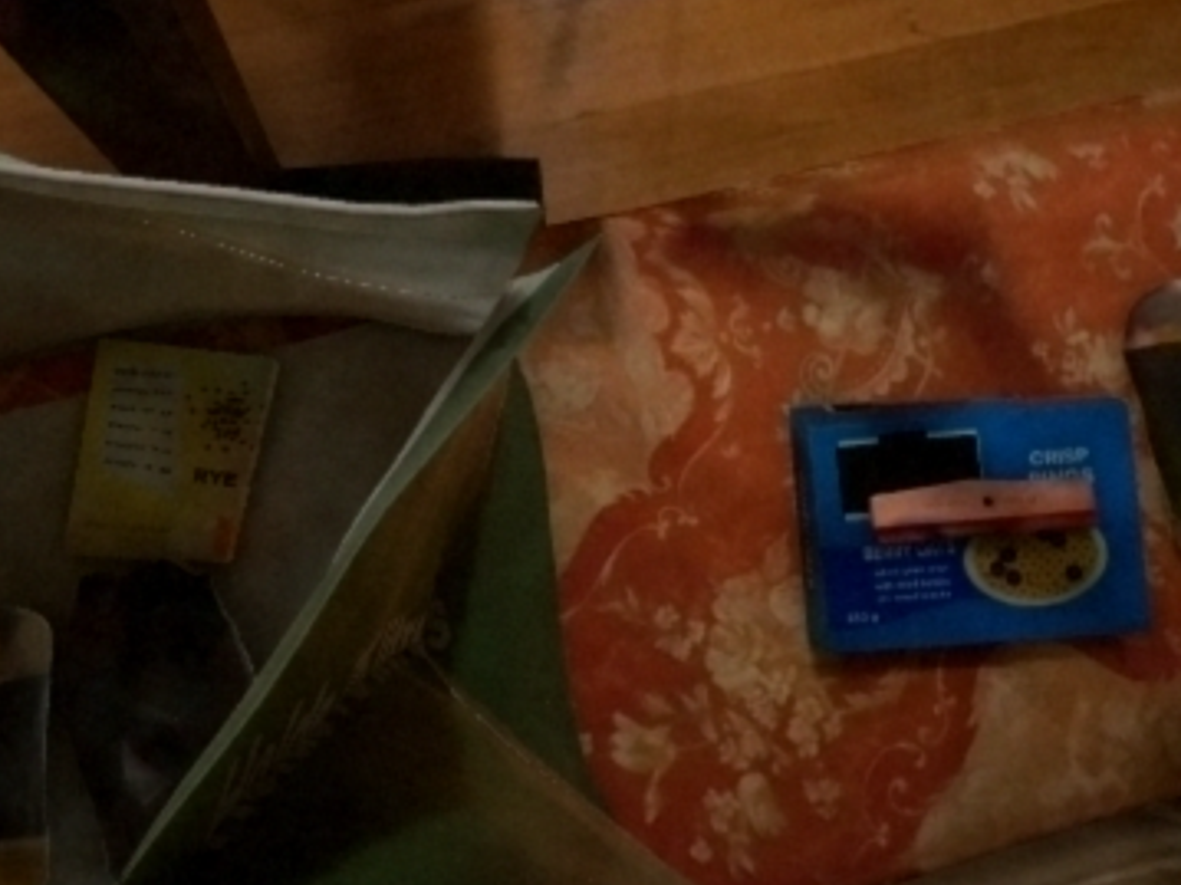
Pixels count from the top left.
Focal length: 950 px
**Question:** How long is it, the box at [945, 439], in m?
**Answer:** 0.200 meters.

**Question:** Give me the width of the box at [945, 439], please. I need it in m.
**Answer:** 0.142 meters.

